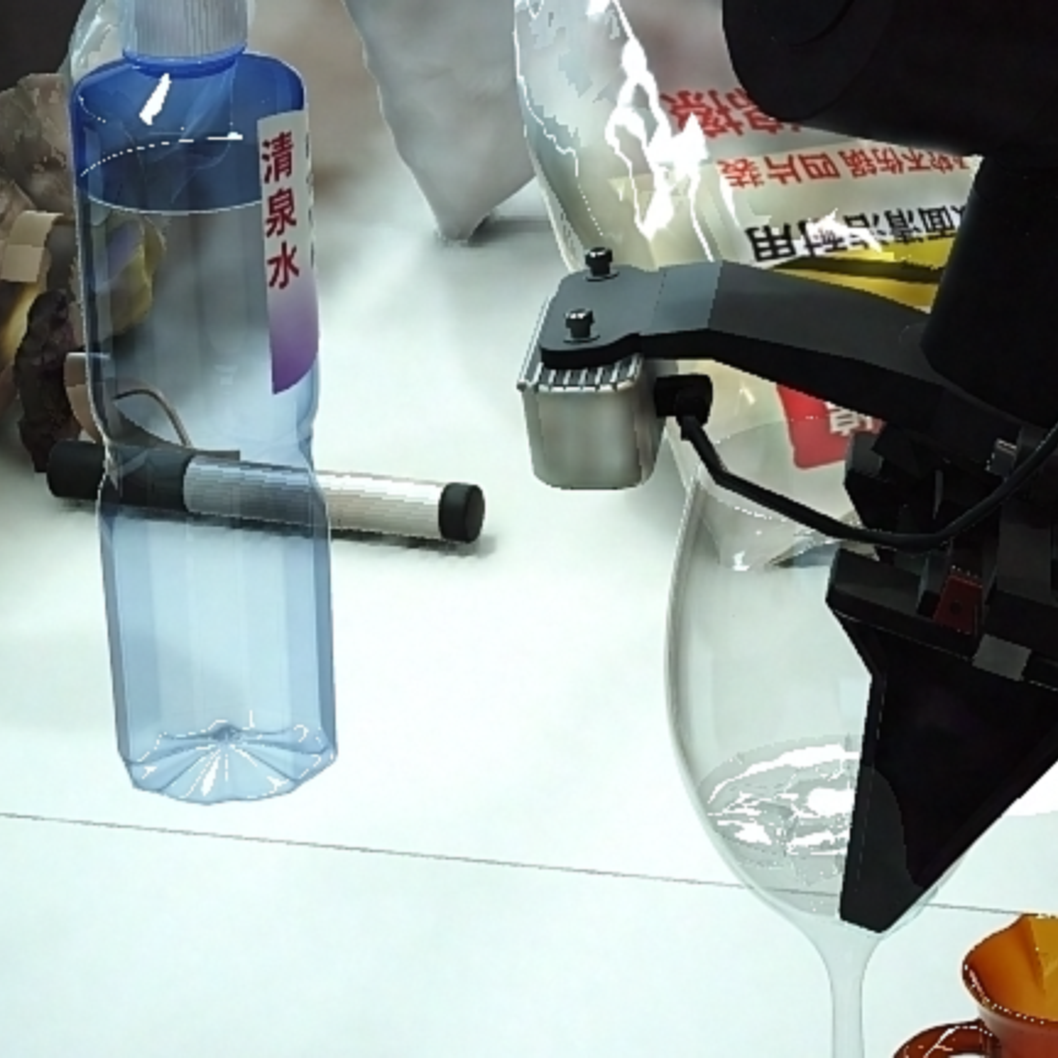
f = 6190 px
(1) Would the blue water bottle near (180, 464) go between two walls 0.03 m apart?
Solution: nope
(2) The blue water bottle near (180, 464) — real length?
Solution: 0.21 m
